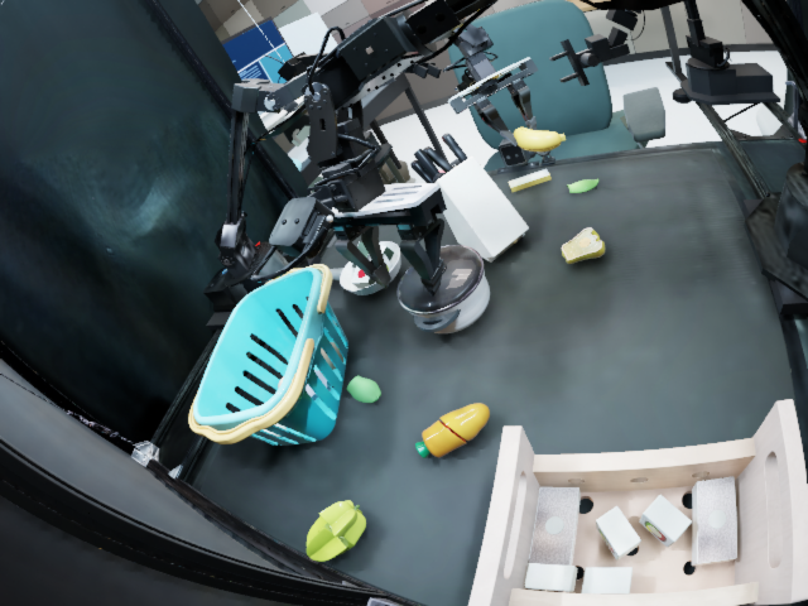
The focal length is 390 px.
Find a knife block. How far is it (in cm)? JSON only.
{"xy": [484, 230], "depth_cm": 53.3}
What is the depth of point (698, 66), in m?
0.52
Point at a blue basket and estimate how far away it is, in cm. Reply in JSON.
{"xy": [274, 294], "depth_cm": 57.2}
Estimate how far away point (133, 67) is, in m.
0.60
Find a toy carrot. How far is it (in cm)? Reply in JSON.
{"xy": [445, 441], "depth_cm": 37.3}
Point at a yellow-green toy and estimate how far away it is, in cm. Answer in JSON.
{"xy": [346, 525], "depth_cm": 34.0}
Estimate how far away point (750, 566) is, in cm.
14.6
